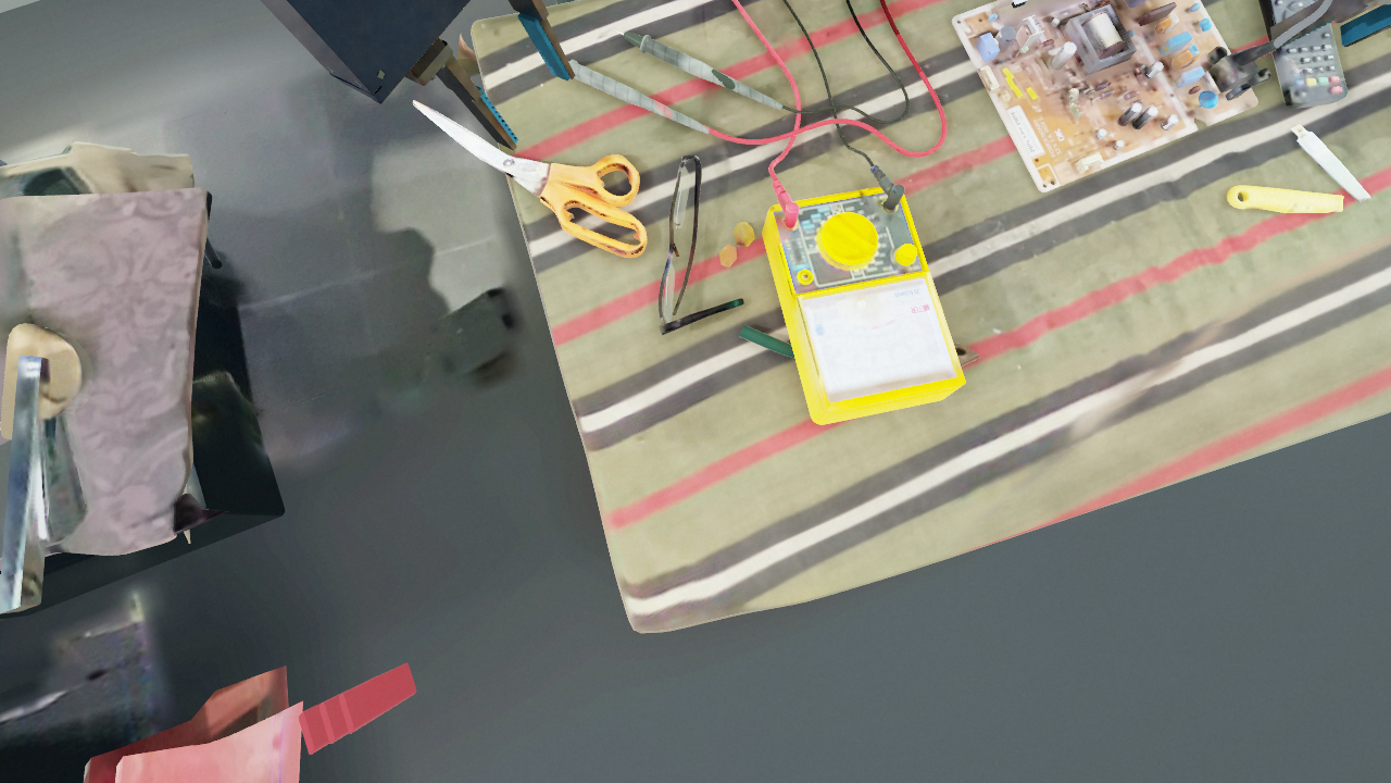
Query: Please work out how wide the yellow multimeter is. Roughly is fine.
Result: The yellow multimeter: about 10 cm.
Query: I need the actual distance from the red probe cable @ 925,79 to the yellow multimeter @ 873,335, not the on-screen one. Roughly is fine.
Result: ~23 cm
Query: what length is the yellow multimeter
Roughly is fine.
Result: It measures roughly 16 cm.
Query: What is the direct line distance between the circuit board @ 1086,120 and the grey probe @ 655,49? Roughly is fine.
Result: roughly 34 cm
Query: What's the distance between the orange scissors @ 547,179 and the black eyeglasses @ 681,202? Roughly is fine.
Result: The distance is about 10 cm.
